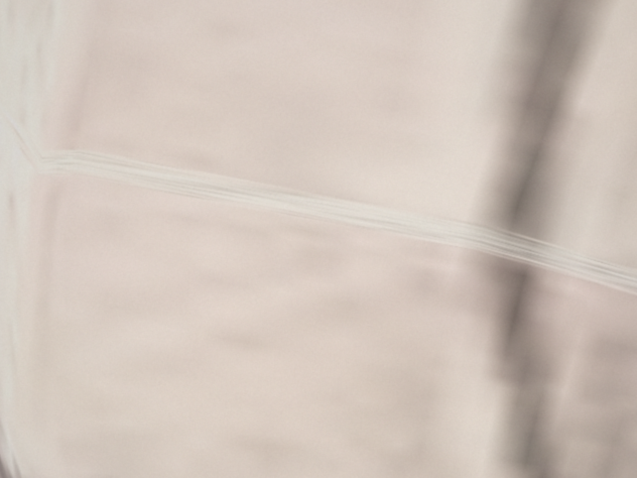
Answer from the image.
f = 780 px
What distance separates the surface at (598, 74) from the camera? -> 31 mm
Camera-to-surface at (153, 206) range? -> 34 mm
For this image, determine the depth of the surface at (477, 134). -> 32 mm
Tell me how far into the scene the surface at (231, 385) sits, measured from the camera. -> 38 mm
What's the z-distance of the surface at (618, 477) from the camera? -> 45 mm
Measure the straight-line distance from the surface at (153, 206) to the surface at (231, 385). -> 10 mm
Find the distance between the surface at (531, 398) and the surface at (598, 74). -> 18 mm
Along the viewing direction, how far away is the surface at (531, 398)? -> 41 mm
